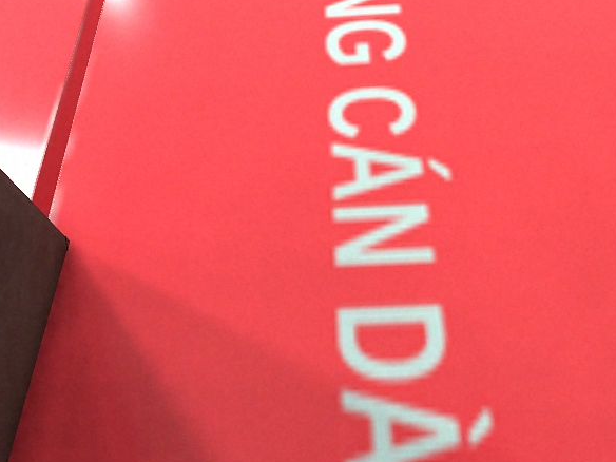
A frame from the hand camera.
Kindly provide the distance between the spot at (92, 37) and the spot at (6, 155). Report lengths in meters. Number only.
0.046
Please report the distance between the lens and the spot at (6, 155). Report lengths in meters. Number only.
0.156
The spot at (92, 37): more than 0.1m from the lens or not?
Yes
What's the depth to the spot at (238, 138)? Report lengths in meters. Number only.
0.092
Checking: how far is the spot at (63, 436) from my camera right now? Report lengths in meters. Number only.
0.070
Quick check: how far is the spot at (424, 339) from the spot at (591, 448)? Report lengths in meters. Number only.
0.018
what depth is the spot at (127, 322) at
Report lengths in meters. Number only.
0.077
